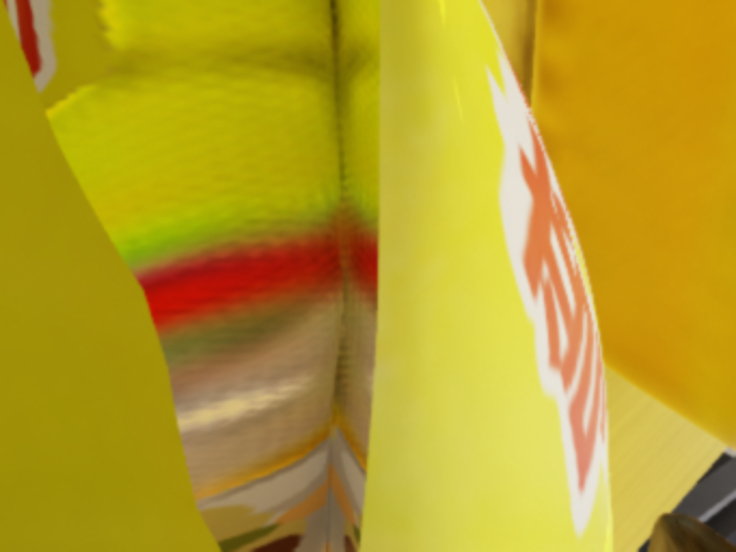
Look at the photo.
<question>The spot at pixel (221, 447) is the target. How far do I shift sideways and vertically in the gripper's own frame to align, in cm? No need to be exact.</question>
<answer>Move the gripper 1 centimetre to the left and 2 centimetres down.</answer>
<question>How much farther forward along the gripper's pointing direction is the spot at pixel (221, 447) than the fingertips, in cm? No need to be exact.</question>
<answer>4 centimetres or so.</answer>
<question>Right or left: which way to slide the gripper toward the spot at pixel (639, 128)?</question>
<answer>Confirmed: right.</answer>
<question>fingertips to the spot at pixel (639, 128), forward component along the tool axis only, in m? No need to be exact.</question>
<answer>It's 0.10 metres.</answer>
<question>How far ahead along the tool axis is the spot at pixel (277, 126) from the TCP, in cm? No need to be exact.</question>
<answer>Still 5 centimetres.</answer>
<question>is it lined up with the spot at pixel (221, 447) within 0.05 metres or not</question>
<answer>yes</answer>
